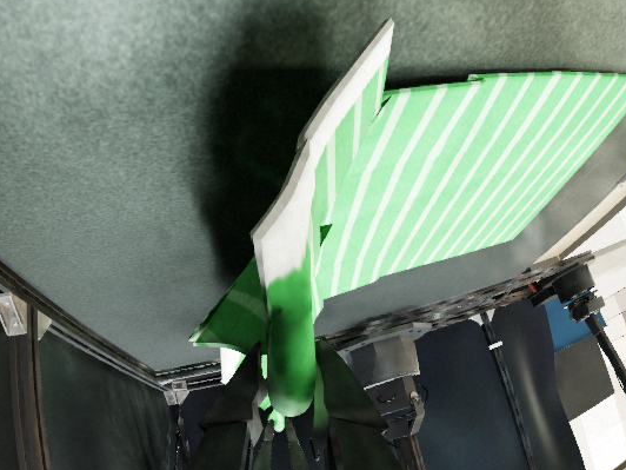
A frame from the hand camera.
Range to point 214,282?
403 mm
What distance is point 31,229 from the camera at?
242 mm
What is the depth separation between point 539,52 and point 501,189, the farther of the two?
158 mm
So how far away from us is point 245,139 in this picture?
236 mm
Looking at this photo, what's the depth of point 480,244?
524 mm
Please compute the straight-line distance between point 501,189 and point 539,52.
178 mm
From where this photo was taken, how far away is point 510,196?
411 mm
